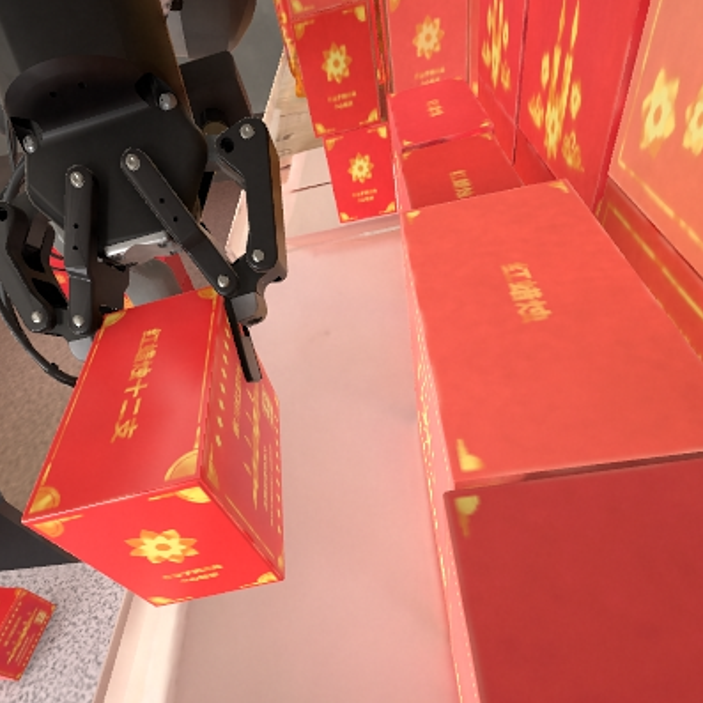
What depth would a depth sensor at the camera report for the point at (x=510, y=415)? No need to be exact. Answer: Approx. 0.11 m
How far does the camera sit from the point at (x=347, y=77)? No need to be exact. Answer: Approx. 0.46 m
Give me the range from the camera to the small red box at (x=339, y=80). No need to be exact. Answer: Approx. 0.47 m
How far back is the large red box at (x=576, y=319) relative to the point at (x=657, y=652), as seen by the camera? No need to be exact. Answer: Approx. 0.07 m
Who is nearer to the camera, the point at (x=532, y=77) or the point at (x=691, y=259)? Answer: The point at (x=691, y=259)
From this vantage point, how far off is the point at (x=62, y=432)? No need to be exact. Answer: Approx. 0.16 m
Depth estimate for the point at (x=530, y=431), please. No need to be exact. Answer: Approx. 0.10 m
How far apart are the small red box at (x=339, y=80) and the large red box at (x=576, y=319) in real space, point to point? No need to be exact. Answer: Approx. 0.40 m
